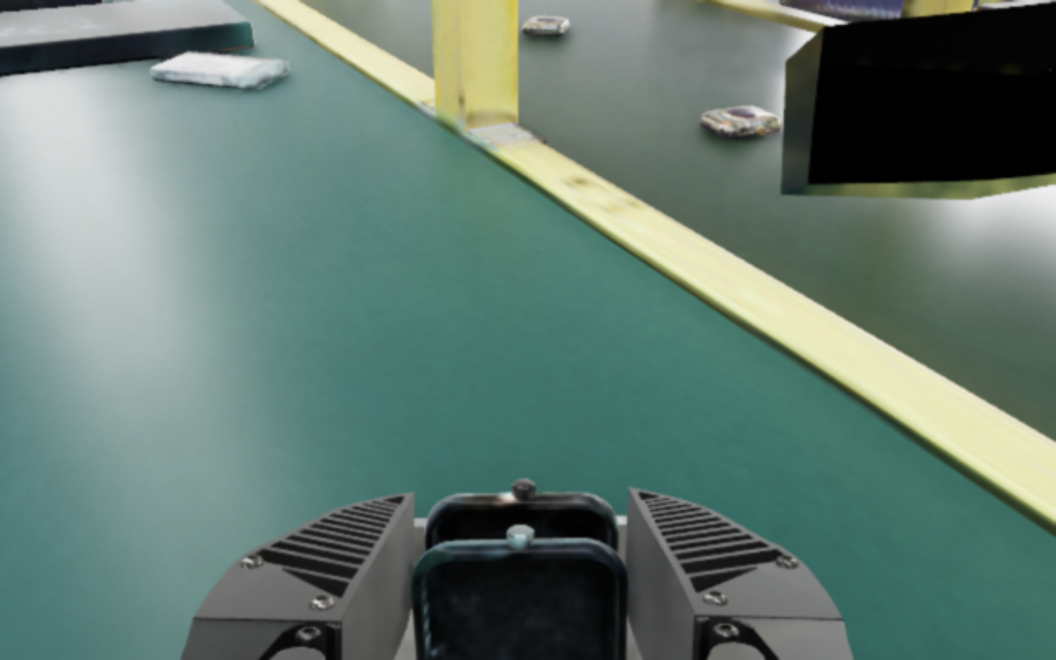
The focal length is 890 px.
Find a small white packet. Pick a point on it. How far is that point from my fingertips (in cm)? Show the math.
Where the fingertips would meet: pixel (520, 544), depth ~ 19.7 cm
Small white packet: pixel (193, 71), depth ~ 64.1 cm
Ahead = object depth - fingertip depth = 64.1 - 19.7 = 44.4 cm
Right of the fingertips ~ -24.0 cm
Down from the fingertips ~ -23.4 cm
Total distance = sqrt(ahead**2 + right**2 + down**2) = sqrt(44.4**2 + (-24.0)**2 + (-23.4)**2) = 55.6 cm
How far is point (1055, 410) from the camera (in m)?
0.317
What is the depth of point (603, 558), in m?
0.185
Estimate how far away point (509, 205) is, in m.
0.463
